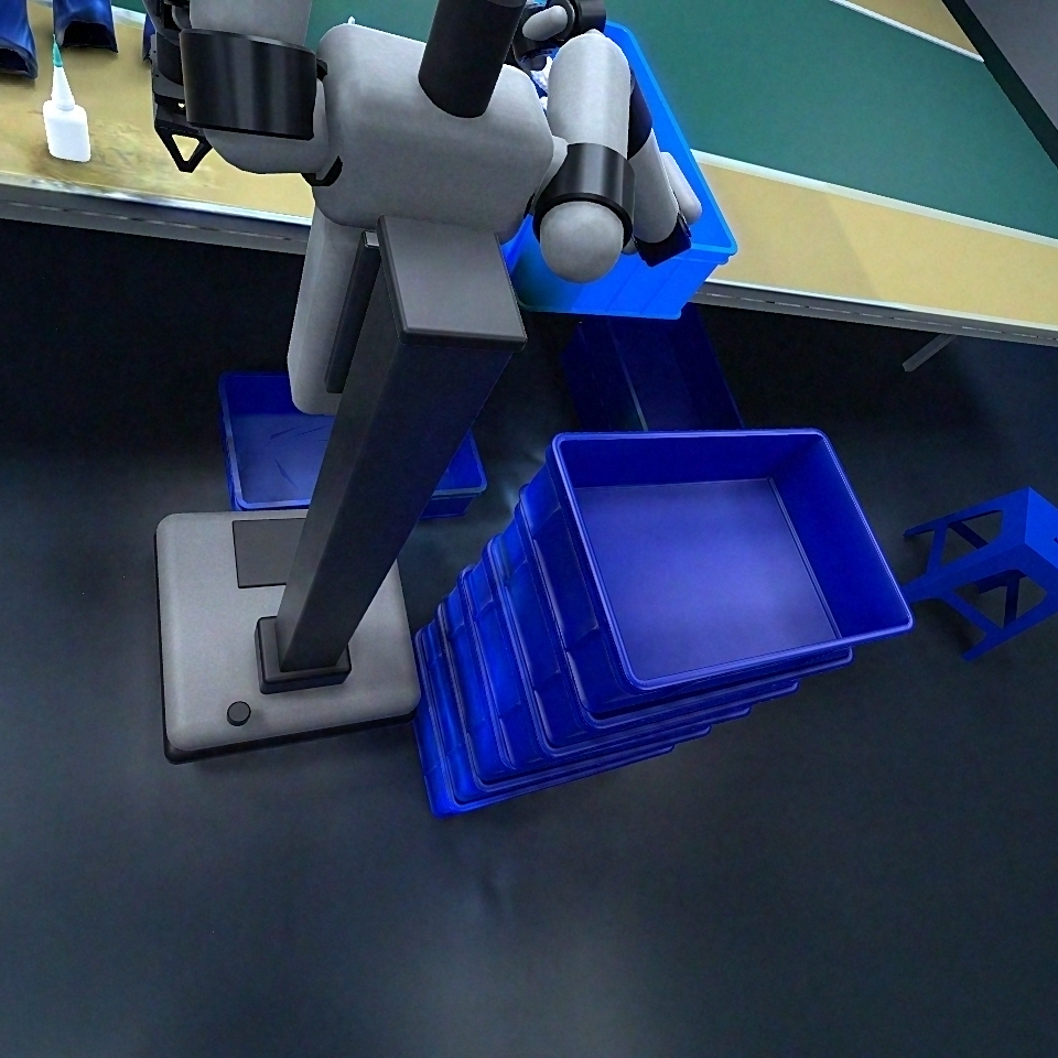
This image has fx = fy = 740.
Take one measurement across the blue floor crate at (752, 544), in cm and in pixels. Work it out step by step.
Real span ≈ 40.2 cm
Edge pixels: (687, 431), (745, 678)
Apparent span = √((745 − 687)² + (678 − 431)²) = 254 px
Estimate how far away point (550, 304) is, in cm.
125.6
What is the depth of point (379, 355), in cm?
65.3
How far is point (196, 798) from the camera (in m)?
1.448
